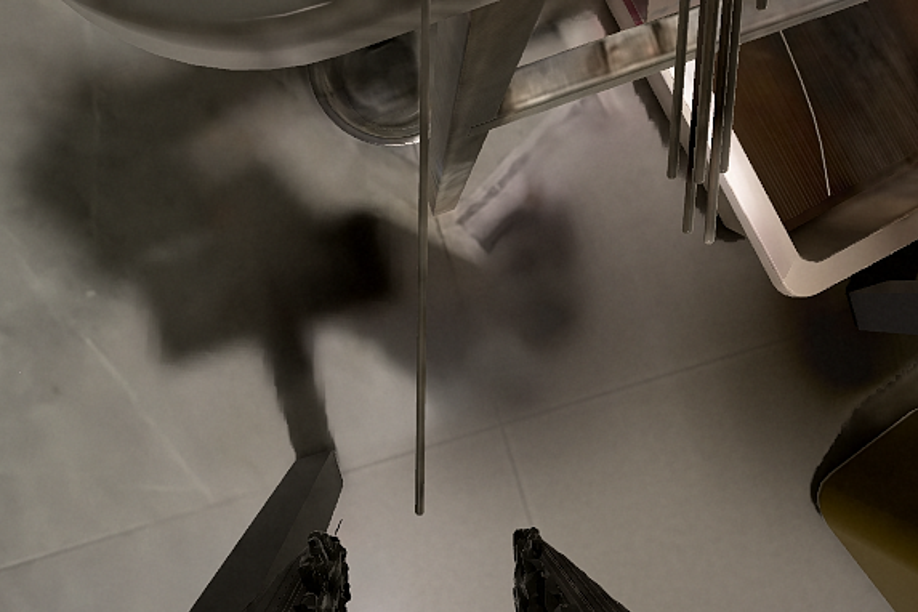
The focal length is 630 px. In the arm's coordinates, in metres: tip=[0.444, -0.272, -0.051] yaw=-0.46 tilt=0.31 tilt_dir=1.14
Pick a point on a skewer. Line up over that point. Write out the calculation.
Skewer: at (423, 303)
Going straight down, the gripper lands at: (423, 493)
Gap right in the image: about -0.001 m
Gap up in the image: about 0.040 m
Image right, in the arm's axes = (cos(yaw), sin(yaw)) = (cos(-0.46), sin(-0.46)) = (0.896, -0.444)
Image up, in the arm's axes = (-sin(yaw), cos(yaw)) = (0.444, 0.896)
Move = gap right * image right + gap up * image up = -0.001 * (0.896, -0.444) + 0.040 * (0.444, 0.896) = (0.017, 0.036) m
Goal = tip + move = (0.444, -0.272) + (0.017, 0.036) = (0.461, -0.236) m
Distance to move = sqrt(0.017^2 + 0.036^2) = 0.040 m
Already lined up (within 0.02 m)? 0.040 >= 0.02, so no
